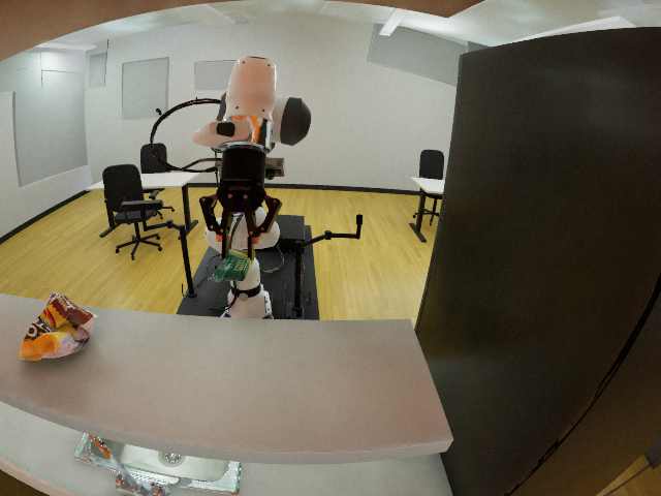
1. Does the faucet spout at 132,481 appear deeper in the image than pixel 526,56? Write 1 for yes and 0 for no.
1
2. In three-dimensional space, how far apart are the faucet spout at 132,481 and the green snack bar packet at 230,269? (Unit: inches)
23 inches
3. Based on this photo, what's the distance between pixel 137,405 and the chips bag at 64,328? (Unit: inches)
6 inches
